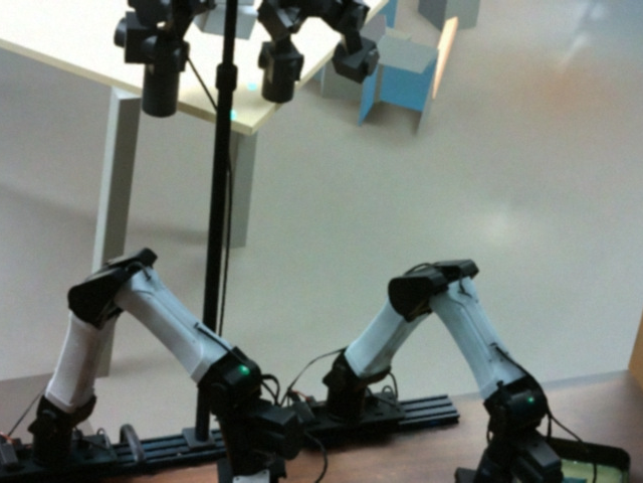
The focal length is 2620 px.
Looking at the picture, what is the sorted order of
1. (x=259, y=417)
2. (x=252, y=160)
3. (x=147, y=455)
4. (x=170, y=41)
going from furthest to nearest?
(x=252, y=160) → (x=170, y=41) → (x=147, y=455) → (x=259, y=417)

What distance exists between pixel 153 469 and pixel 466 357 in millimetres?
581

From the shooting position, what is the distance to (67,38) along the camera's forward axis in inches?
208.94

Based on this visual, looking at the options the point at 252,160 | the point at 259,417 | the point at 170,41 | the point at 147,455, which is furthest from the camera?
the point at 252,160

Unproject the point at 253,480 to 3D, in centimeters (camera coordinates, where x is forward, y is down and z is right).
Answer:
(389.3, 35.4, -10.1)

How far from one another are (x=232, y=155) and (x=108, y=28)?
64.0cm

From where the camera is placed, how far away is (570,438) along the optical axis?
14.423ft

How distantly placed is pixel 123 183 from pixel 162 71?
355mm

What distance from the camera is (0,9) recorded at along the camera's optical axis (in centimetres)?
537.4

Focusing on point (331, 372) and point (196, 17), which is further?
point (196, 17)

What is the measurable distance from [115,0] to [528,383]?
1.830 m

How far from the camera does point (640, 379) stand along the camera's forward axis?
453.4 cm

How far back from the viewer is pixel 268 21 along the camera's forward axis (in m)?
5.091

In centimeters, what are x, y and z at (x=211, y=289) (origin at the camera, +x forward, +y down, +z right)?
(408.1, 7.4, -17.1)

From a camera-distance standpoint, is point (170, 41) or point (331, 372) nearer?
point (331, 372)

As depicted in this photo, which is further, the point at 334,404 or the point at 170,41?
the point at 170,41

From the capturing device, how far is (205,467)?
423.6cm

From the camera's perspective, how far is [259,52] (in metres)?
5.155

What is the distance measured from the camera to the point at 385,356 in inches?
164.05

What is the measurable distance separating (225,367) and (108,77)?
149.8cm

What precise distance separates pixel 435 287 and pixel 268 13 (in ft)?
4.182

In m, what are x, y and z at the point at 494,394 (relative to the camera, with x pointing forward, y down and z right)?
(3.925, 0.229, 0.260)

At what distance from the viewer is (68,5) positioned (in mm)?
5416
